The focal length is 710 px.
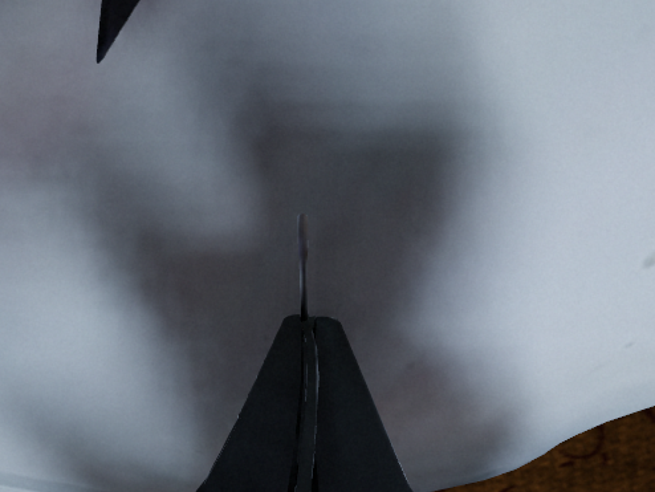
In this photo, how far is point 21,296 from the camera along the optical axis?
12.9 centimetres

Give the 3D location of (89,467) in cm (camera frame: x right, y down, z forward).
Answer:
(-5.4, 5.0, 15.9)

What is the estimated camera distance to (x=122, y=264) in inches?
4.79

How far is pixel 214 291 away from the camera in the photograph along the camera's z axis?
0.399 ft

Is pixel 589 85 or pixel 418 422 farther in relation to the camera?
pixel 418 422

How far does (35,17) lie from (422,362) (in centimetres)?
8.4

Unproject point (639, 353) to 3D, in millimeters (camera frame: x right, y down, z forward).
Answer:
(60, 21, 137)

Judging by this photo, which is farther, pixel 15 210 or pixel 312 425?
pixel 15 210

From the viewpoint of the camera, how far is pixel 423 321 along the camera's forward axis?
122mm

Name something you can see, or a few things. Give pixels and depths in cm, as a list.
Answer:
- thin dark rod (302, 243): 7.9 cm

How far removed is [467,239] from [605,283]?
2.7 cm

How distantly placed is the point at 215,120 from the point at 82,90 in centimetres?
2.1

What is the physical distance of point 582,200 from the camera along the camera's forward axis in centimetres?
11.0

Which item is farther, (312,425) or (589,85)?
(589,85)

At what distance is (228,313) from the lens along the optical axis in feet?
0.41

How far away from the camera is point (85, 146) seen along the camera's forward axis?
0.368 feet

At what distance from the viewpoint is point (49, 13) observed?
4.07 inches

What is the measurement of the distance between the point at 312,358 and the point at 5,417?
0.329 feet
